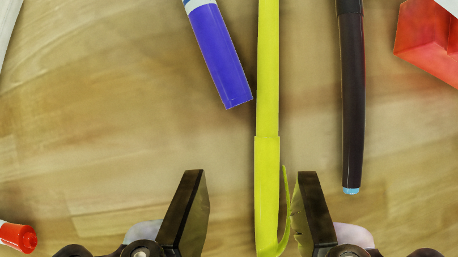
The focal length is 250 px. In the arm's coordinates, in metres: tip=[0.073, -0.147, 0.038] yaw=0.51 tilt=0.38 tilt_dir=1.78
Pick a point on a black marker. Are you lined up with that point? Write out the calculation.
Black marker: pixel (348, 82)
Going straight down, the gripper lands at: (245, 175)
Offset right in the picture: about 0.046 m
Offset up in the picture: about 0.043 m
Picture right, in the arm's axes = (cos(yaw), sin(yaw)) = (cos(0.51), sin(0.51)) = (0.873, 0.488)
Picture up, in the arm's axes = (-sin(yaw), cos(yaw)) = (-0.488, 0.873)
Move = offset right * picture right + offset up * picture up = 0.046 * (0.873, 0.488) + 0.043 * (-0.488, 0.873) = (0.019, 0.060) m
Target = tip + move = (0.073, -0.147) + (0.019, 0.060) = (0.092, -0.087) m
Distance to move = sqrt(0.019^2 + 0.060^2) = 0.063 m
Lined up (within 0.02 m)? 0.063 >= 0.02, so no
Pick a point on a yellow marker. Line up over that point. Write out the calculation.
Yellow marker: pixel (264, 64)
Going straight down, the gripper lands at: (245, 175)
Offset right in the picture: about 0.008 m
Offset up in the picture: about 0.049 m
Picture right, in the arm's axes = (cos(yaw), sin(yaw)) = (cos(0.51), sin(0.51)) = (0.873, 0.488)
Picture up, in the arm's axes = (-sin(yaw), cos(yaw)) = (-0.488, 0.873)
Move = offset right * picture right + offset up * picture up = 0.008 * (0.873, 0.488) + 0.049 * (-0.488, 0.873) = (-0.017, 0.047) m
Target = tip + move = (0.073, -0.147) + (-0.017, 0.047) = (0.056, -0.100) m
Distance to move = sqrt((-0.017)^2 + 0.047^2) = 0.050 m
Lined up before the move (within 0.02 m)? 0.050 >= 0.02, so no
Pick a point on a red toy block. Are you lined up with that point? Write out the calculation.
Red toy block: pixel (424, 17)
Going straight down, the gripper lands at: (245, 175)
Offset right in the picture: about 0.081 m
Offset up in the picture: about 0.075 m
Picture right, in the arm's axes = (cos(yaw), sin(yaw)) = (cos(0.51), sin(0.51)) = (0.873, 0.488)
Picture up, in the arm's axes = (-sin(yaw), cos(yaw)) = (-0.488, 0.873)
Move = offset right * picture right + offset up * picture up = 0.081 * (0.873, 0.488) + 0.075 * (-0.488, 0.873) = (0.034, 0.105) m
Target = tip + move = (0.073, -0.147) + (0.034, 0.105) = (0.107, -0.042) m
Distance to move = sqrt(0.034^2 + 0.105^2) = 0.110 m
Lined up (within 0.02 m)? 0.110 >= 0.02, so no
